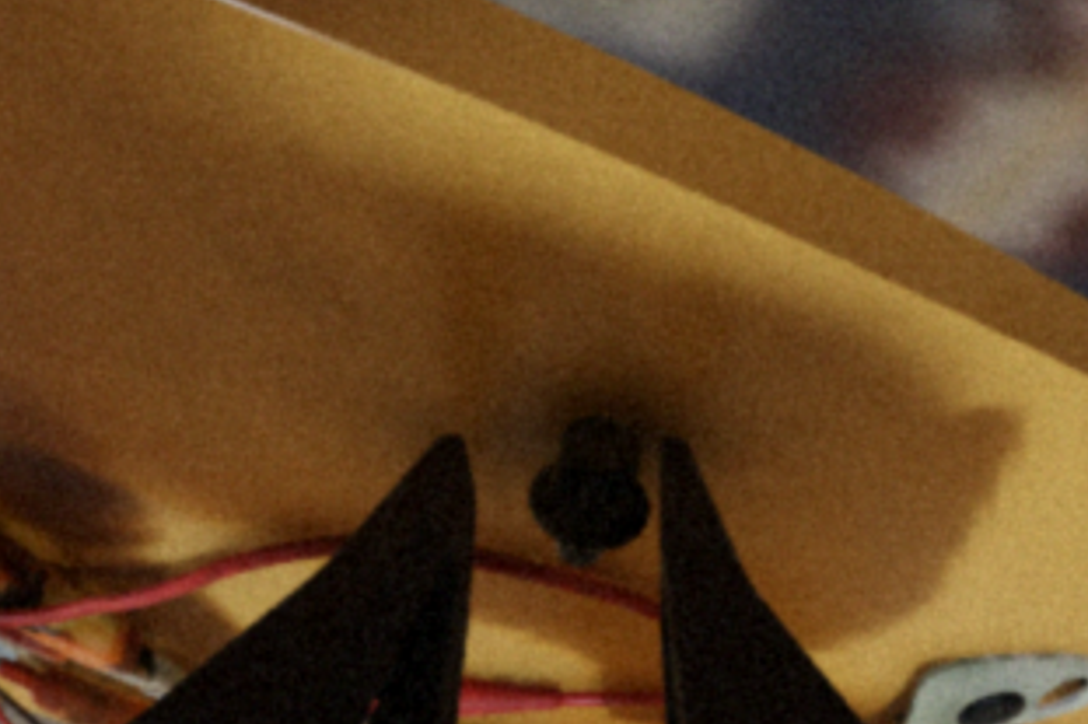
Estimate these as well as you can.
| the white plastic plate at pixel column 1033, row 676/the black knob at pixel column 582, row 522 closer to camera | The black knob. |
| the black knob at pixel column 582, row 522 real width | 1.7 cm. |
